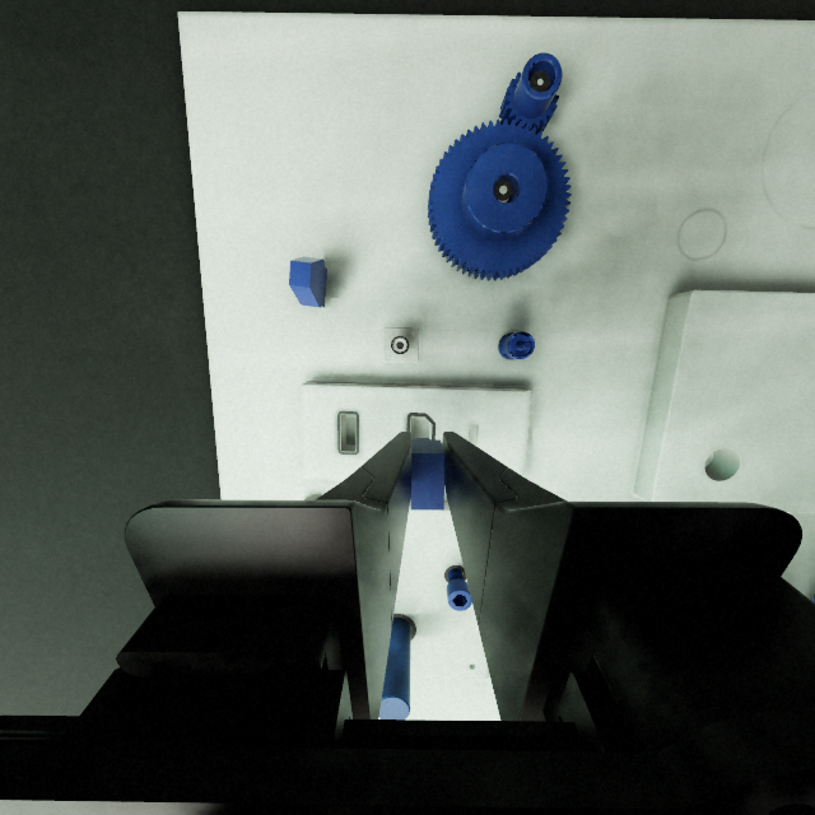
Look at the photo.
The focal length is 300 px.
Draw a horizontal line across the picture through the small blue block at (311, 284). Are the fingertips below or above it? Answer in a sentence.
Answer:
The fingertips appear below the small blue block at (311, 284) in the picture.
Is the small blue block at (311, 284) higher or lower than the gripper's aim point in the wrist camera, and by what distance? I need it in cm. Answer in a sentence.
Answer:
From the hand camera's perspective, the small blue block at (311, 284) is offset from the gripper centerline by 5 cm up.
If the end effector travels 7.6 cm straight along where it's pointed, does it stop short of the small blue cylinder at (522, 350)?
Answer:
Nope
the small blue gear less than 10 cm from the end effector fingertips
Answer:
Nope
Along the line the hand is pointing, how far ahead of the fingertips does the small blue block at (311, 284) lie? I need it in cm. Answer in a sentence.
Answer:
The approach depth from the fingertips to the small blue block at (311, 284) is about 4 cm.
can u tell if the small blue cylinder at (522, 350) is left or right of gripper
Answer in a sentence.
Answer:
Horizontally, the small blue cylinder at (522, 350) is offset from the gripper to the right.
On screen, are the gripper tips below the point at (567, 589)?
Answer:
Nope.
